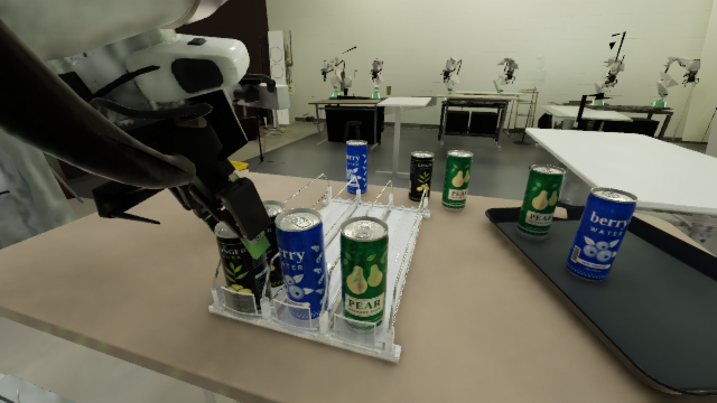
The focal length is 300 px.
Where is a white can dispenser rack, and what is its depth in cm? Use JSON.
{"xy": [356, 341], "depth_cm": 32.4}
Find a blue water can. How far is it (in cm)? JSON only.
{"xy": [617, 211], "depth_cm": 39.1}
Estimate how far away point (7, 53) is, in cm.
6.1
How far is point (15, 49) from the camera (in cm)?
6.3
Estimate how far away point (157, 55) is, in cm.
19.9
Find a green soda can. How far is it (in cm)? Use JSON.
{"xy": [359, 261], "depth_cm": 29.8}
